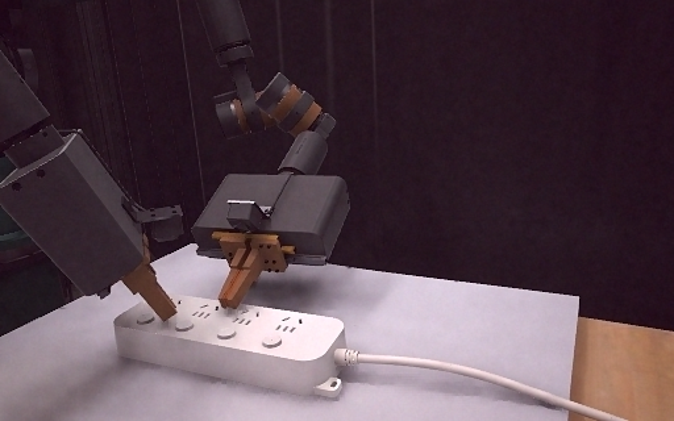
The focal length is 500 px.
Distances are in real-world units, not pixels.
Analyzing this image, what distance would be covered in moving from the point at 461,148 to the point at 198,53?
1.043 meters

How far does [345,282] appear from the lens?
22.04 inches

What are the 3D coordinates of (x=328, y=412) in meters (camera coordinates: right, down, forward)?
(-0.006, 0.143, 0.351)

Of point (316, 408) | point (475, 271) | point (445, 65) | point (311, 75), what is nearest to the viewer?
point (316, 408)

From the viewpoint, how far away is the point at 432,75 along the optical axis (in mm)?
1421

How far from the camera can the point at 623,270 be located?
52.37 inches

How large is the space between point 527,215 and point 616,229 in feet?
0.748

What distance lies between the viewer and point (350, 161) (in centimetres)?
163.4

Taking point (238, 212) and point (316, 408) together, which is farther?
point (238, 212)

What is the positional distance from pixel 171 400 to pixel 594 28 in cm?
126.9

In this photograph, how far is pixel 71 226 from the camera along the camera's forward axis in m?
0.312

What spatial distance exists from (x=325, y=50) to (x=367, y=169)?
1.346 ft

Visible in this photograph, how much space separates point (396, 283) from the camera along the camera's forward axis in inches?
21.62

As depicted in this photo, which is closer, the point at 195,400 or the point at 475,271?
the point at 195,400

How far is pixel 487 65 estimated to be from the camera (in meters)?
1.354

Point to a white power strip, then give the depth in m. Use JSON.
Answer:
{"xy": [300, 344], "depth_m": 0.383}

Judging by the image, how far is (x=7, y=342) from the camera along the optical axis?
1.546 ft

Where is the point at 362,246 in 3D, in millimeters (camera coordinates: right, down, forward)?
(88, 125, 1713)
